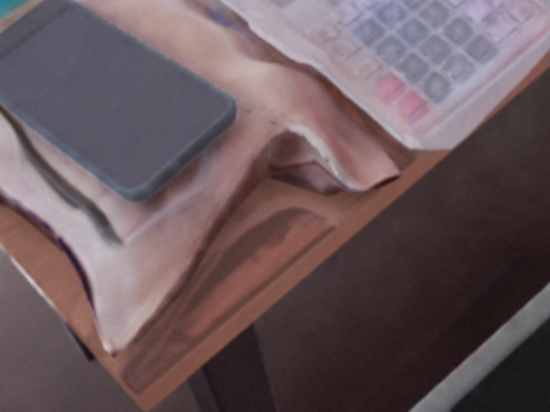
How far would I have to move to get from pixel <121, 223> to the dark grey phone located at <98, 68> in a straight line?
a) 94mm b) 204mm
a
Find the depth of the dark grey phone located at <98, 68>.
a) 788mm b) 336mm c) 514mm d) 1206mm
c
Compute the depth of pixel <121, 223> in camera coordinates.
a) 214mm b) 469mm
b
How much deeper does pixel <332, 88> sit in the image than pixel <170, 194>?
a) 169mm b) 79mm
b
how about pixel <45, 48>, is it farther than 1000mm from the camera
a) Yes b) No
b
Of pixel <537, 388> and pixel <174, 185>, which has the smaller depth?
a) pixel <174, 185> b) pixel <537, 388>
a
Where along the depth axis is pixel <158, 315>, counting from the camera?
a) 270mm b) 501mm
b
